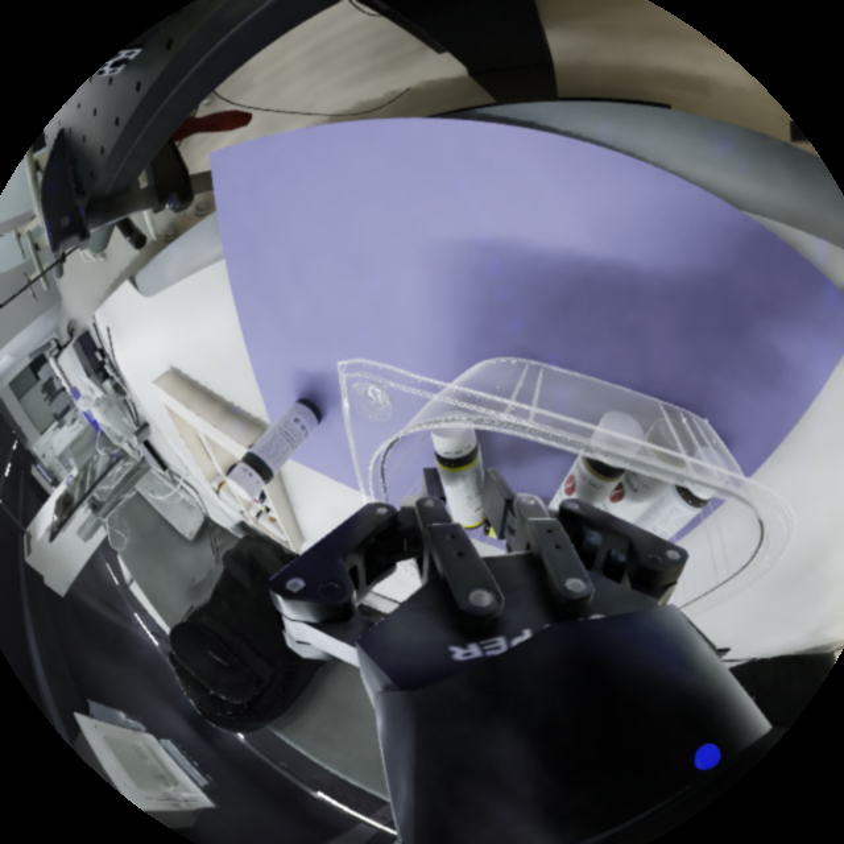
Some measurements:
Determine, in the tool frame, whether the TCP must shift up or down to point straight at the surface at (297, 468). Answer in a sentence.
In the end effector's frame, the vertical direction toward the surface at (297, 468) is down.
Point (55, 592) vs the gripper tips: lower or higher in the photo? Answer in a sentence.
Point (55, 592) is lower in the photo.
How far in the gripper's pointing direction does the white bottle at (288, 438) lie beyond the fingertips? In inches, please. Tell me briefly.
About 1.4 inches, forward only.
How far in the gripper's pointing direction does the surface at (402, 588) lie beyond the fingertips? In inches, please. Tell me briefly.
About 8.6 inches, forward only.
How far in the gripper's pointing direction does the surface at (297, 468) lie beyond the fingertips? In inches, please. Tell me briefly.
About 5.5 inches, forward only.
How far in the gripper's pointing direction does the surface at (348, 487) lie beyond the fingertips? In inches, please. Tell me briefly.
About 4.3 inches, forward only.
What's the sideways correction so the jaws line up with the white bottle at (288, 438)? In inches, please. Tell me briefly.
4.0 inches left, approximately.
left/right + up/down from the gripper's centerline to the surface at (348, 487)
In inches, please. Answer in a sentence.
Move the gripper 3.1 inches left and 2.1 inches down.
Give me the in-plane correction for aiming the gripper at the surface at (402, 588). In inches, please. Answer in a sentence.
Move 1.4 inches left and 10.9 inches down.
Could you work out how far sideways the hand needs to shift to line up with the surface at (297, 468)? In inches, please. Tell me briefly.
About 5.4 inches left, I think.
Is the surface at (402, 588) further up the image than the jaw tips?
No.
